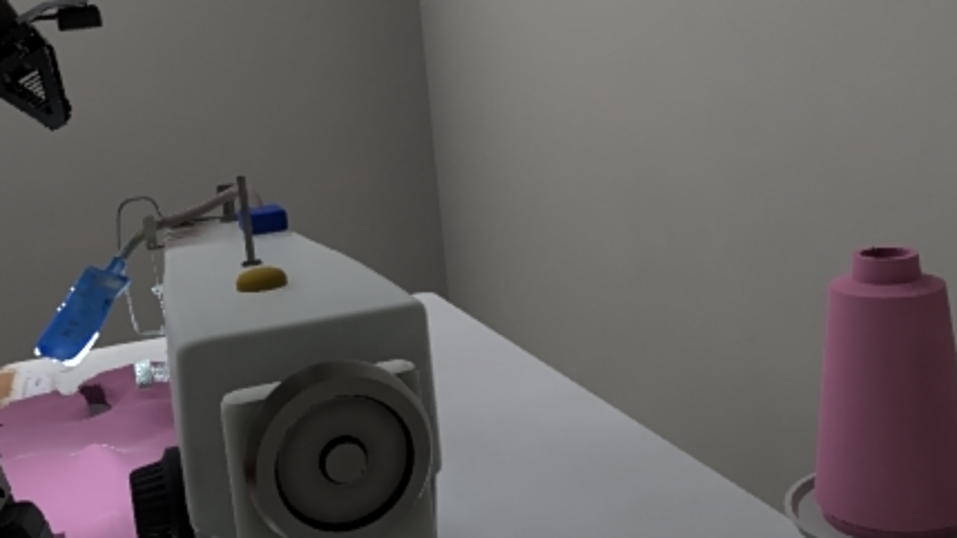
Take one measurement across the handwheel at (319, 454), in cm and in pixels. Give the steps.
Actual span: about 7.5 cm
Edges: (243, 454), (432, 454)
Span in pixels = 432 - 243 = 189 px
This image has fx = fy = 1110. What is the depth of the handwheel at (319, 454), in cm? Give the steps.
Depth = focal length * actual span / span in pixels = 1110 * 7.5 / 189 = 44.0 cm
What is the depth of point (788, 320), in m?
1.587
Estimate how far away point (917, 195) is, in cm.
129.8
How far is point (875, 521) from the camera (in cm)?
47.7
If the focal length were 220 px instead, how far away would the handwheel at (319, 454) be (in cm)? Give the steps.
Depth = focal length * actual span / span in pixels = 220 * 7.5 / 189 = 8.7 cm
